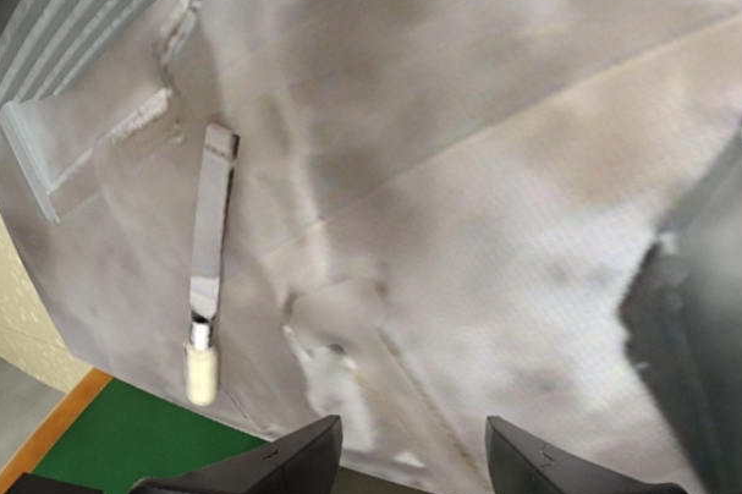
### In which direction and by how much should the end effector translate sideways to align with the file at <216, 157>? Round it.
left by 10 cm

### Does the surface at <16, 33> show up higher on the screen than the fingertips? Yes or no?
yes

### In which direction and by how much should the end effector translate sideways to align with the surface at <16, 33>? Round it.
left by 19 cm

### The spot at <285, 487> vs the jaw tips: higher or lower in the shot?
lower

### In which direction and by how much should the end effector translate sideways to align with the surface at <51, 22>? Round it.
left by 17 cm

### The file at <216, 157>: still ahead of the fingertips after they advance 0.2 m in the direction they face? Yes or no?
no

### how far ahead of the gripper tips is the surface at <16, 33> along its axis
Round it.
4 cm

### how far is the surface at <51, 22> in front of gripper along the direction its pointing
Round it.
5 cm

